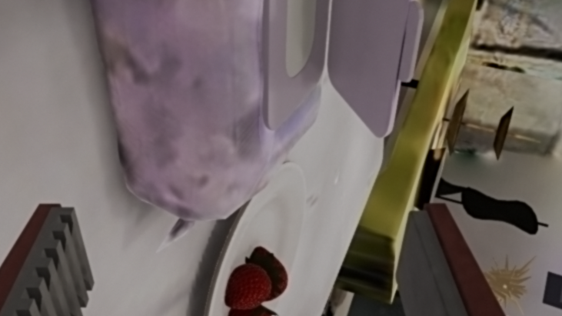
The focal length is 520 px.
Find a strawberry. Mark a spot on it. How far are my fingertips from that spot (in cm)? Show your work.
Where the fingertips would meet: pixel (243, 244), depth: about 9.9 cm
Strawberry: pixel (254, 286), depth: about 33.5 cm
Ahead = object depth - fingertip depth = 33.5 - 9.9 = 23.6 cm
Right of the fingertips: about -0.1 cm
Down from the fingertips: about 7.3 cm
Straight-line distance = sqrt(ahead^2 + right^2 + down^2) = sqrt(23.6^2 + (-0.1)^2 + 7.3^2) = 24.7 cm
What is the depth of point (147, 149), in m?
0.20
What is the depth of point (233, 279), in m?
0.34
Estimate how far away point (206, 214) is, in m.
0.21
